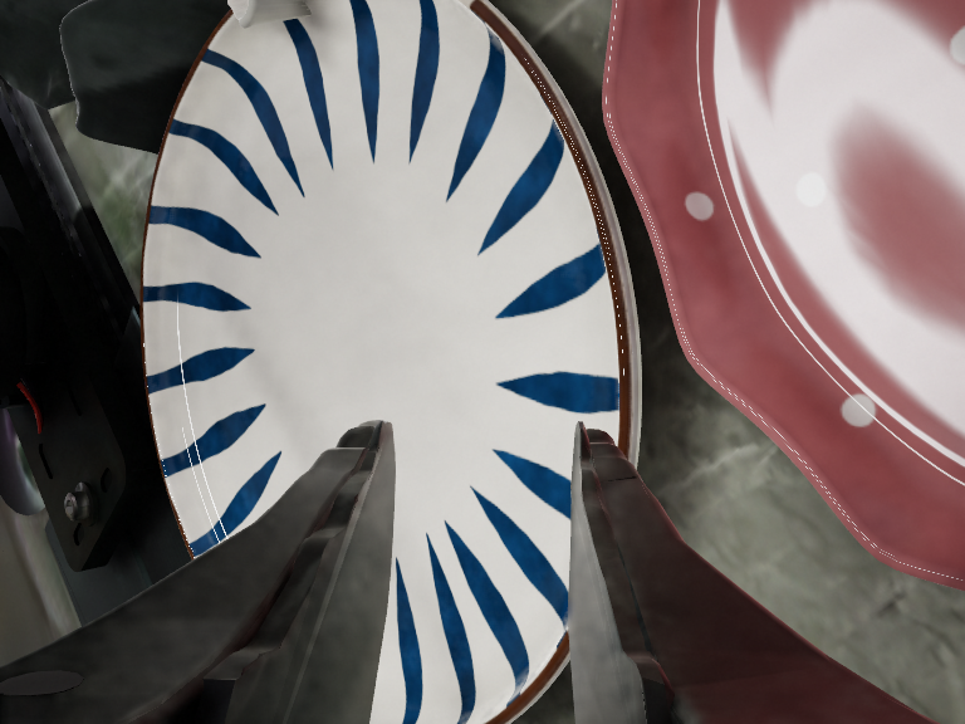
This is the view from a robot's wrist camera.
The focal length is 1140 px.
**Question:** Gripper pointing at the point at (934, 341) with under 3.3 cm of offset from its axis?
**Answer:** no

**Question:** Should the TCP slide left or right to align with the point at (450, 161)? Reply in plain English.
**Answer:** Relative to my fingers, the point at (450, 161) is on my left.

**Question:** Along the approach direction, how far is the point at (450, 161) past the fingertips in cm? Round it. Reply in plain English.
**Answer:** The forward offset of the point at (450, 161) from the gripper's fingertips along the approach axis is 12 cm.

**Question:** How far should the end effector advance along its axis to be level with the point at (934, 341) in cm? Round it. Reply in plain English.
**Answer:** The forward distance from the fingertips along the tool axis to the point at (934, 341) is 4 cm.

**Question:** How far off are the gripper fingertips from the point at (488, 475) in cm? Round it. Reply in plain English.
**Answer:** Straight-line range from the fingertips to the point at (488, 475): 13 cm.

